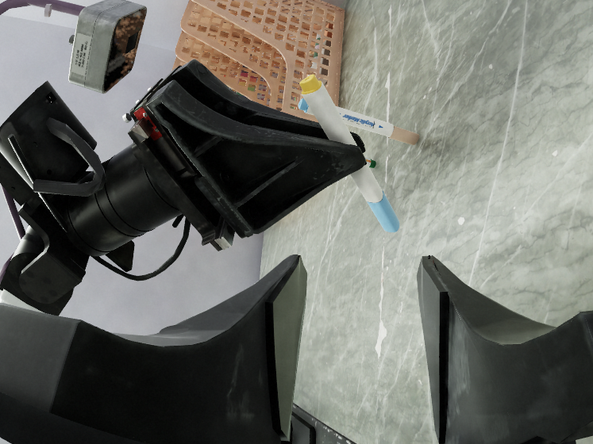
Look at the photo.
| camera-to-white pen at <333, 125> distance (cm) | 22.1 |
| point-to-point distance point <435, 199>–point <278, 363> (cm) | 26.1 |
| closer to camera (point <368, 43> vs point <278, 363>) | point <278, 363> |
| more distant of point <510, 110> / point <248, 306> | point <510, 110> |
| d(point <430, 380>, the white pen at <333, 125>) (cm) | 15.0 |
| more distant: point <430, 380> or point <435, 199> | point <435, 199> |
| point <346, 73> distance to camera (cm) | 58.3 |
